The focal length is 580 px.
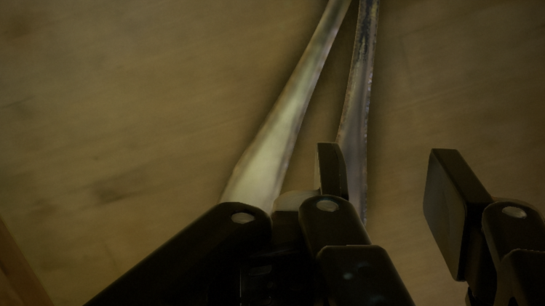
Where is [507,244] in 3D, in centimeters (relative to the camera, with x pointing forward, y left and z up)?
(11.1, -4.5, -1.8)

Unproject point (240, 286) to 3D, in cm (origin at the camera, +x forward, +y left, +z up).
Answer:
(11.8, 0.7, -2.7)

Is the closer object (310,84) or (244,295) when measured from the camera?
(244,295)

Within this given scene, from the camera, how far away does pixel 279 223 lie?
0.419 feet

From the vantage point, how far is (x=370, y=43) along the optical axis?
20.2cm

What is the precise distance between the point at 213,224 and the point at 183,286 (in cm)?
2.0

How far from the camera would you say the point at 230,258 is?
0.360ft

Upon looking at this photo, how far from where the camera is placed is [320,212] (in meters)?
0.121

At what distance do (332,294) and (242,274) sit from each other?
28 mm

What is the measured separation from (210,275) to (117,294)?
0.017 m

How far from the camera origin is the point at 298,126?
8.91 inches

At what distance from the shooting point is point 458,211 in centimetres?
13.8

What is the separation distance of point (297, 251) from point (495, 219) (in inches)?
1.67

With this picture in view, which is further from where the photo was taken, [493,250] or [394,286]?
[493,250]

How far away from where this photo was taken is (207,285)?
10.4 centimetres

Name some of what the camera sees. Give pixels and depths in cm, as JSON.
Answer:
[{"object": "silver spoon", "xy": [259, 190], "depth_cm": 24.1}]

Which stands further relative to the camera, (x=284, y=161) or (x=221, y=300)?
(x=284, y=161)

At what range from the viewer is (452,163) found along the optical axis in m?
0.154
